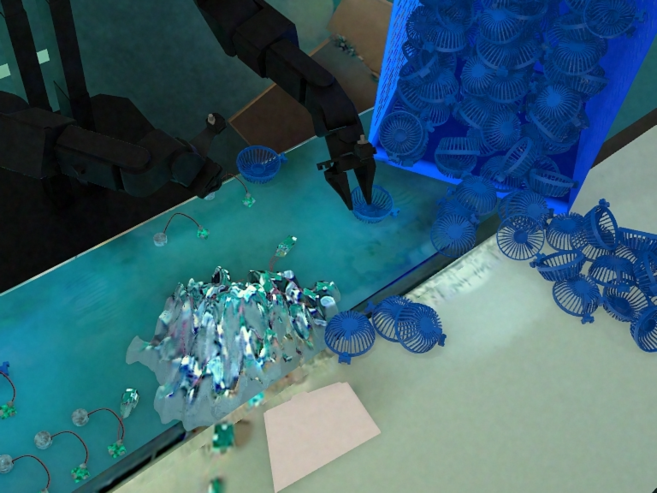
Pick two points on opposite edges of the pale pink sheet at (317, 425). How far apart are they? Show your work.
Real span ≈ 16.5 cm
Endpoints: (269, 453), (360, 401)
Span in the image = √((360 − 269)² + (453 − 401)²) = 105 px
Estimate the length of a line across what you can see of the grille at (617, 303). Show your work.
Real span ≈ 9.9 cm
Endpoints: (598, 306), (650, 300)
Span in the image = √((650 − 598)² + (306 − 300)²) = 52 px
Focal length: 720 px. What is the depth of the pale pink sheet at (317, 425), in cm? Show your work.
Depth = focal length × real span ÷ span in the image = 720 × 16.5 ÷ 105 = 113.1 cm
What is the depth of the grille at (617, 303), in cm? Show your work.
Depth = focal length × real span ÷ span in the image = 720 × 9.9 ÷ 52 = 137.1 cm
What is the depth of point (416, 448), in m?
1.12
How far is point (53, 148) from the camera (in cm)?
114.5
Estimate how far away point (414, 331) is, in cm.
118.3
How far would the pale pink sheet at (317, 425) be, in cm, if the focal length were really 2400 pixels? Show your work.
Depth = focal length × real span ÷ span in the image = 2400 × 16.5 ÷ 105 = 377.1 cm
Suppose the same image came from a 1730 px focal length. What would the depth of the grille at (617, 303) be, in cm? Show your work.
Depth = focal length × real span ÷ span in the image = 1730 × 9.9 ÷ 52 = 329.4 cm
